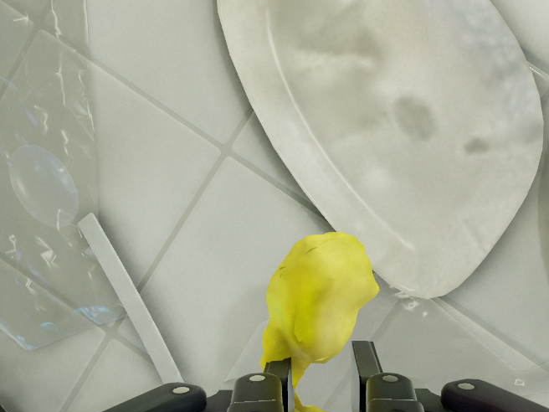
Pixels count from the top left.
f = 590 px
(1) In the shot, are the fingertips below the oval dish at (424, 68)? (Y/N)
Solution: Y
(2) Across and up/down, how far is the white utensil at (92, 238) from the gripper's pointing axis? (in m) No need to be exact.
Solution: 0.11 metres to the left, 0.03 metres up
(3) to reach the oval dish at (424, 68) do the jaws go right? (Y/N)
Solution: Y
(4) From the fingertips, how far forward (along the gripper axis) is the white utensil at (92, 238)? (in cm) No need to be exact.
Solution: ~10 centimetres
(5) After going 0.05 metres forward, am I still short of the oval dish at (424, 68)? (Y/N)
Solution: Y
